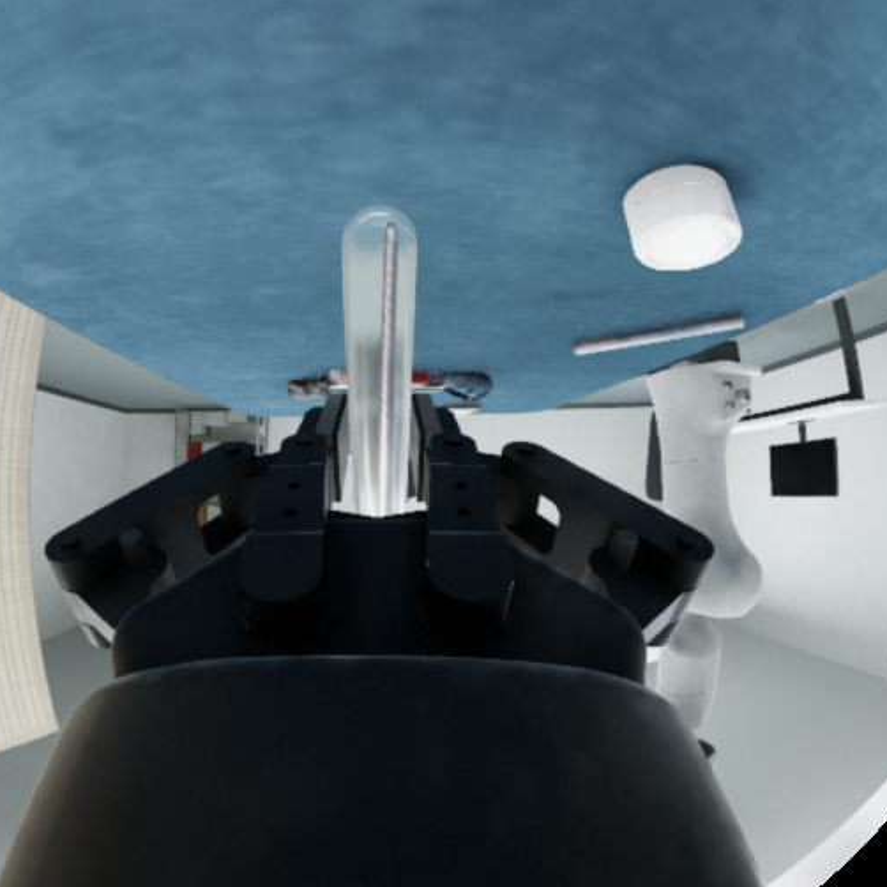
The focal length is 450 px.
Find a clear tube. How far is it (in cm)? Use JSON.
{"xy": [371, 318], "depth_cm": 12.2}
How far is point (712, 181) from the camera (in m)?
0.16
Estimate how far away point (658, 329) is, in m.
0.40
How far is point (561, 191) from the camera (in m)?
0.20
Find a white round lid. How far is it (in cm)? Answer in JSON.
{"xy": [656, 211], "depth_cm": 16.9}
